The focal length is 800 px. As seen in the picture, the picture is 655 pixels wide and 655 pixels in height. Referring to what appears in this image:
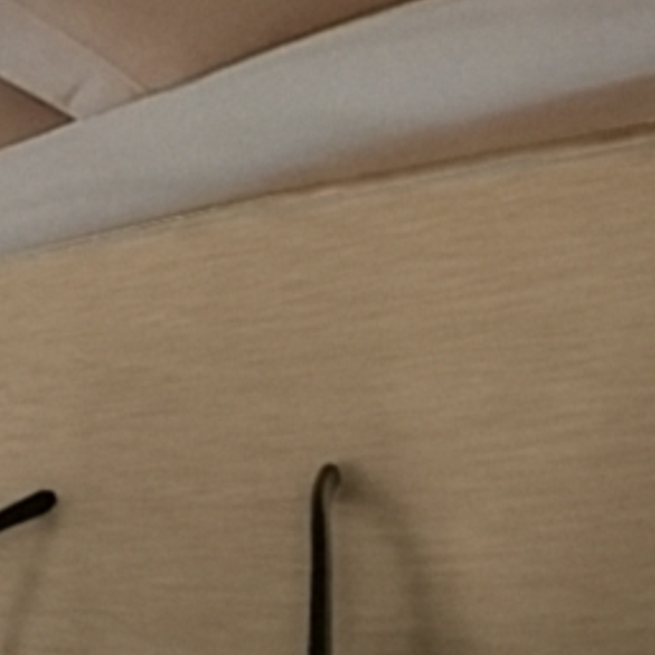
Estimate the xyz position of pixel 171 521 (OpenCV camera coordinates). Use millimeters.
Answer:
(-48, 60, 235)

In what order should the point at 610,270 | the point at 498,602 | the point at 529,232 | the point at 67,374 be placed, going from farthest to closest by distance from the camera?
1. the point at 67,374
2. the point at 529,232
3. the point at 610,270
4. the point at 498,602

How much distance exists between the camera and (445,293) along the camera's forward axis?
0.793 ft

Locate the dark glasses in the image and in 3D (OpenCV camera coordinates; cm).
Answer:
[318,592], at (-0.2, 5.7, 16.6)

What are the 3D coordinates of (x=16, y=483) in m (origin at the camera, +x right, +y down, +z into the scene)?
(-0.113, 0.058, 0.272)

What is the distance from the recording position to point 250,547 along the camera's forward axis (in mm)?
219

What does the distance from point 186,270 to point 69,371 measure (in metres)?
0.060

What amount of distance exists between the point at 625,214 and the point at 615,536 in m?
0.101

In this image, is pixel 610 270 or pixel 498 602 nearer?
pixel 498 602

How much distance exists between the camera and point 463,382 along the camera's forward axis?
222mm

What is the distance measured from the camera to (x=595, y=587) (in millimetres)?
174

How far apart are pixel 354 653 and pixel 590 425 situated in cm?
8.4

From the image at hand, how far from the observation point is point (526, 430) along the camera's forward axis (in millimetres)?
205

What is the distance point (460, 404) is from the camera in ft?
0.714

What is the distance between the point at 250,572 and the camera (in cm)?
21.5

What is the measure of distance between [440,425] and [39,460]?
0.487ft

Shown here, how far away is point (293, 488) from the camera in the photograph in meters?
0.225
